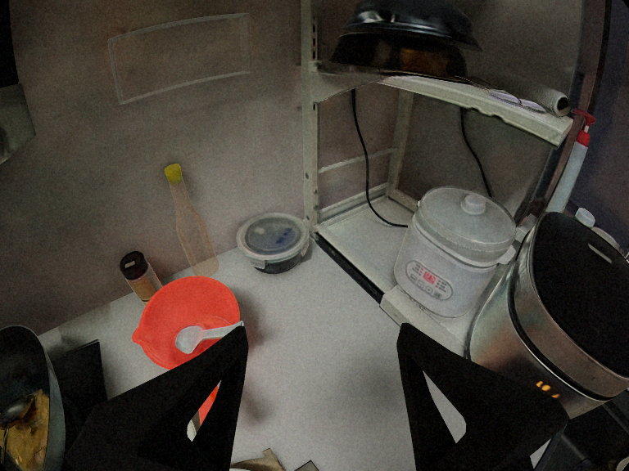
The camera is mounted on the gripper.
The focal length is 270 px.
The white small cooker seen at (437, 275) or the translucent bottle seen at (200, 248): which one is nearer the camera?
The white small cooker
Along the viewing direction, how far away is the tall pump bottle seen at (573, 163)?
~0.339 metres
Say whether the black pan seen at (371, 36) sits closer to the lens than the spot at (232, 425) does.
No
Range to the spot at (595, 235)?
~0.275 metres
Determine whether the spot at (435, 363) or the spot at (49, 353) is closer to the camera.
The spot at (435, 363)
